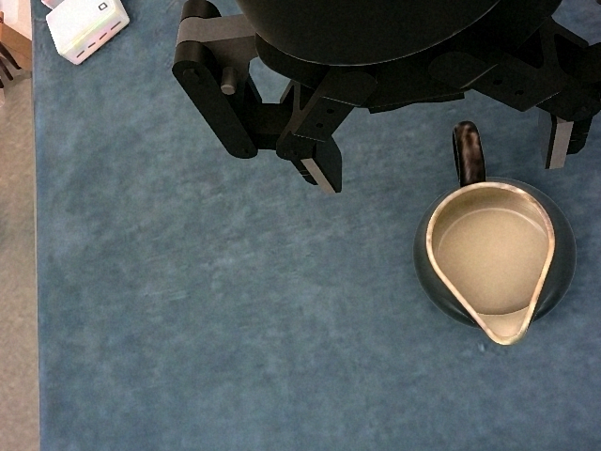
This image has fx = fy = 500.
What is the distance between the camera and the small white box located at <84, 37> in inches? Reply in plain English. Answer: The estimated depth of the small white box located at <84, 37> from the camera is 18.5 inches.
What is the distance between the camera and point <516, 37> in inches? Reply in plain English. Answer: The estimated depth of point <516, 37> from the camera is 5.3 inches.
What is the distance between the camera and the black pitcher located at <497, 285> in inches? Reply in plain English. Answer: The estimated depth of the black pitcher located at <497, 285> from the camera is 12.3 inches.
